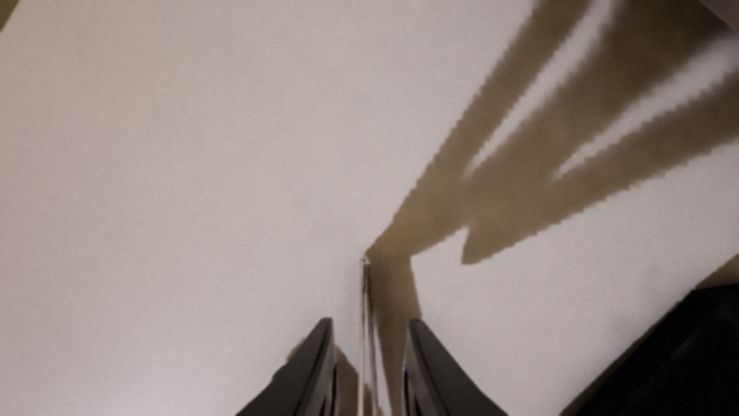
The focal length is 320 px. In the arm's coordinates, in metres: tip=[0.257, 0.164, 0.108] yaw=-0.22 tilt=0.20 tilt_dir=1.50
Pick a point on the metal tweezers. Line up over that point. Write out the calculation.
Metal tweezers: pixel (363, 278)
Where the gripper would land: (369, 317)
Offset right in the picture: about -0.002 m
Offset up in the picture: about 0.015 m
Picture right, in the arm's axes = (cos(yaw), sin(yaw)) = (cos(-0.22), sin(-0.22)) = (0.976, -0.218)
Picture up, in the arm's axes = (-sin(yaw), cos(yaw)) = (0.218, 0.976)
Move = offset right * picture right + offset up * picture up = -0.002 * (0.976, -0.218) + 0.015 * (0.218, 0.976) = (0.001, 0.015) m
New position = tip + move = (0.257, 0.164) + (0.001, 0.015) = (0.258, 0.179) m
Length of the move = sqrt(0.001^2 + 0.015^2) = 0.015 m
Lined up before the move (within 0.02 m)? 0.015 < 0.02, so yes
